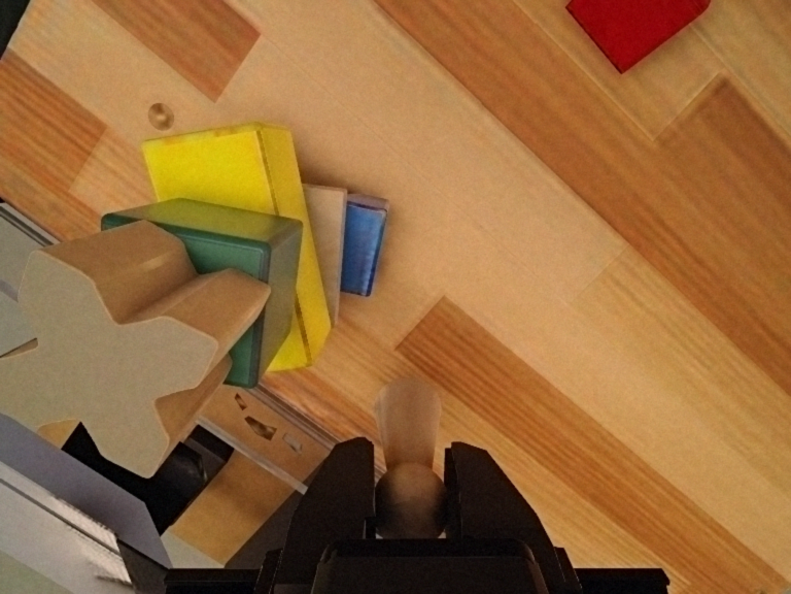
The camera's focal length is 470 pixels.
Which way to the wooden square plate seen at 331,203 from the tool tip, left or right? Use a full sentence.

Compared with the jaws, the wooden square plate seen at 331,203 is off to the left.

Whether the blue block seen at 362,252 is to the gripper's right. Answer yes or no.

no

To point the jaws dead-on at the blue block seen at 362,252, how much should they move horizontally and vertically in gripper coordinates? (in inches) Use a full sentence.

The alignment correction needed for the blue block seen at 362,252 in gripper coordinates is 0.6 inches to the left and 2.3 inches up.

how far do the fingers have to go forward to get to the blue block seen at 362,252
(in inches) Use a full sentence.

Measured along the approach axis, the fingertips are short of the blue block seen at 362,252 by 1.3 inches.

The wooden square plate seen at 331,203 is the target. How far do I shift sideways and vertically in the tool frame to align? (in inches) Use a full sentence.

The sideways and vertical offset from the gripper's axis to the wooden square plate seen at 331,203 is 0.9 inches to the left and 2.9 inches up.

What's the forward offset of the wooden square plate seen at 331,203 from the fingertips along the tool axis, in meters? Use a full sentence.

Measured along the approach axis, the fingertips are short of the wooden square plate seen at 331,203 by 0.025 meters.

